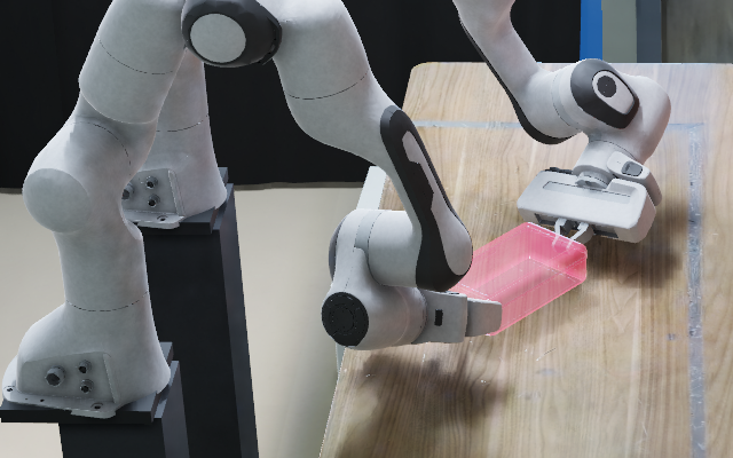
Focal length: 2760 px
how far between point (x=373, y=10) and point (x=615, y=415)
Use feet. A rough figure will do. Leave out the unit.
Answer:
7
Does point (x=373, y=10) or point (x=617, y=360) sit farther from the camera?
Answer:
point (x=373, y=10)
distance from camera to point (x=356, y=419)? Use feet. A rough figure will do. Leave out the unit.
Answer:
12
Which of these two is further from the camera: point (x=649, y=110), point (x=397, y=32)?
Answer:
point (x=397, y=32)
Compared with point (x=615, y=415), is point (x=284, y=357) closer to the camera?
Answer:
No.
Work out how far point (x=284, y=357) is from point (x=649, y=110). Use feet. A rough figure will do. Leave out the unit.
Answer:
5
